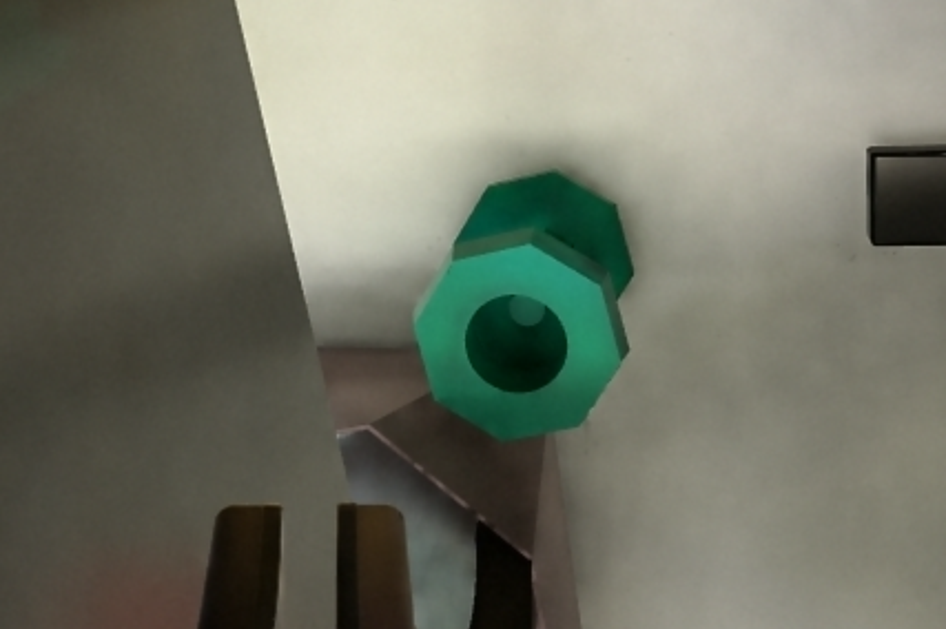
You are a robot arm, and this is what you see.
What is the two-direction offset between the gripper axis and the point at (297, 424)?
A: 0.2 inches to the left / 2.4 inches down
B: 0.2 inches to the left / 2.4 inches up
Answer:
A
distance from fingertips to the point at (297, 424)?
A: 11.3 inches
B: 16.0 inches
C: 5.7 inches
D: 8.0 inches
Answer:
D
